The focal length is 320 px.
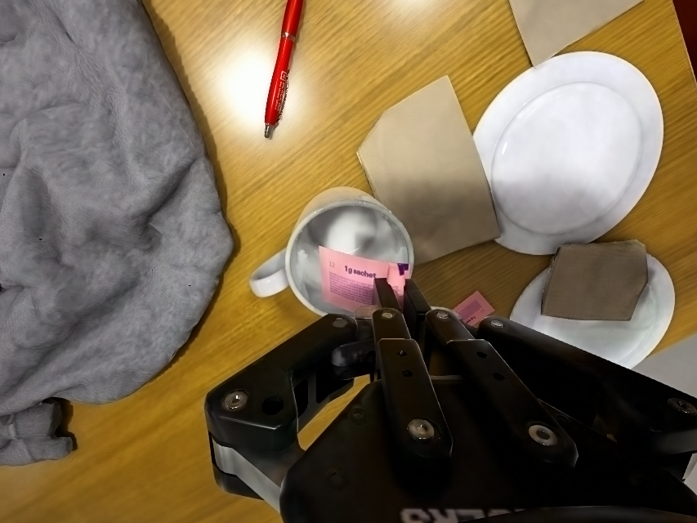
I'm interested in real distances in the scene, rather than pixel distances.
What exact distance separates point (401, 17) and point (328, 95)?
8.7cm

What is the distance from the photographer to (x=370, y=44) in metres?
0.287

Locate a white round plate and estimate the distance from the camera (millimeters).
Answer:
(564, 117), 308 millimeters

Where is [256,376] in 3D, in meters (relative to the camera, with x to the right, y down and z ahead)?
(-0.026, 0.032, 0.088)

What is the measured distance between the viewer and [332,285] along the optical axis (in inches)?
7.52

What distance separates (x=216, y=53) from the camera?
0.918ft

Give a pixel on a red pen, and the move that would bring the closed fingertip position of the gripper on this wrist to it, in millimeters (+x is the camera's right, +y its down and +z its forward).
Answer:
(283, 72), offset (-80, -182, 108)

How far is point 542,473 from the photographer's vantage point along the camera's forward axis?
0.066 meters

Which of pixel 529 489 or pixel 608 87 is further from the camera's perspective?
pixel 608 87

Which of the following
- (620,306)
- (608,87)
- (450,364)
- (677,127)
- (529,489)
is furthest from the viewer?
(620,306)

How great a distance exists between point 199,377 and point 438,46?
0.440 meters

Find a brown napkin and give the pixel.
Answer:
(574, 269)

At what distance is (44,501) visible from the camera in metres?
0.450

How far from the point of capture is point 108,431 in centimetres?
41.4

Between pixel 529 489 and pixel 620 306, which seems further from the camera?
pixel 620 306

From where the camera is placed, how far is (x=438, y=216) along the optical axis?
1.123ft

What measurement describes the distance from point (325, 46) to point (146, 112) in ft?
0.529

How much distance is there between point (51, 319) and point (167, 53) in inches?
10.66

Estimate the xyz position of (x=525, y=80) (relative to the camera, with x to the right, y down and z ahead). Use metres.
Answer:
(0.159, -0.164, 0.303)

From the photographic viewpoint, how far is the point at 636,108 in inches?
12.48
